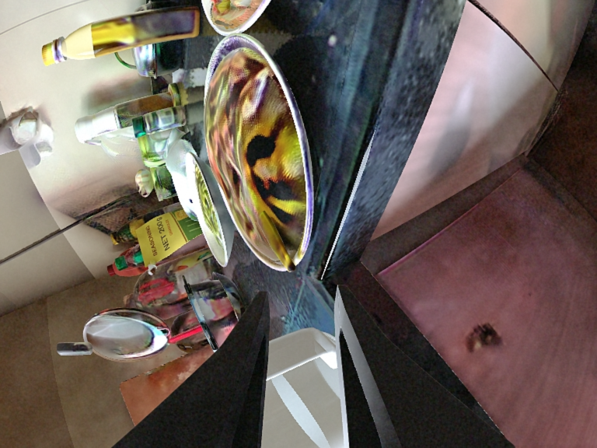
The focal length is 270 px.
Operator: What distance separates the yellow seasoning packet seen at <177, 225> from the white bowl seen at <233, 28>?
a. 33 centimetres b. 51 centimetres c. 22 centimetres
Robot: b
Operator: If I'm looking through this camera, how far away is the white bowl seen at <233, 28>?
a. 14 centimetres b. 10 centimetres
Robot: a
Operator: Depth-wise, the bottle seen at <161, 101> or pixel <123, 294>: which comes first?
a. pixel <123, 294> b. the bottle seen at <161, 101>
Robot: b
Operator: Next: pixel <424, 85> or the yellow seasoning packet seen at <177, 225>, which is closer to the camera?
a. the yellow seasoning packet seen at <177, 225> b. pixel <424, 85>
Robot: b
Operator: How far away from the viewer does pixel <107, 247> sit?
a. 71 centimetres b. 140 centimetres c. 276 centimetres
Robot: a
Operator: How far does the camera sit from pixel <429, 205>?
a. 46 centimetres b. 9 centimetres c. 15 centimetres d. 27 centimetres
Robot: d
Operator: camera to pixel <69, 209> distance pls
a. 38 centimetres b. 55 centimetres
Robot: b
Operator: Where along the depth axis is pixel <14, 124>, counting from the camera?
a. 111 centimetres b. 212 centimetres c. 58 centimetres d. 31 centimetres
Robot: d
